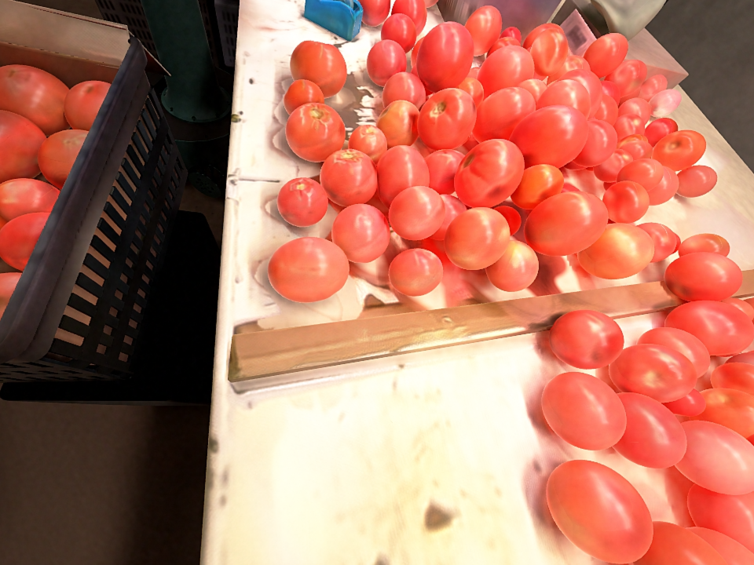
Measured across, the loose tomato at (322,274) comes to 0.09 meters.
The straight-line distance between the tan wooden board at (339,349) and the black rectangular slab at (180,287) is 0.40 meters.
Of the black rectangular slab at (180,287) and the tan wooden board at (339,349), the lower depth value goes to the tan wooden board.
